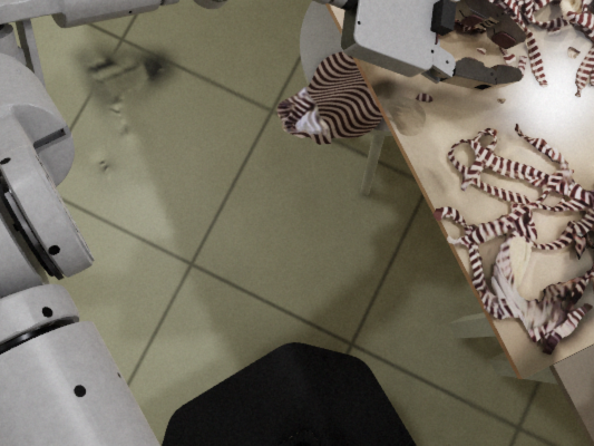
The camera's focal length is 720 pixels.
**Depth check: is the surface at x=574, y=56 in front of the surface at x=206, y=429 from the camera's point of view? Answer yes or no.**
yes

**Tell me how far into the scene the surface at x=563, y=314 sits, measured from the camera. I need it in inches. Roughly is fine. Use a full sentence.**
In camera coordinates, the surface at x=563, y=314 has a depth of 41 in.

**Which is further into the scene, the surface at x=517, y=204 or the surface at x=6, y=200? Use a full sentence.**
Of the two, the surface at x=517, y=204 and the surface at x=6, y=200, the farther is the surface at x=517, y=204.

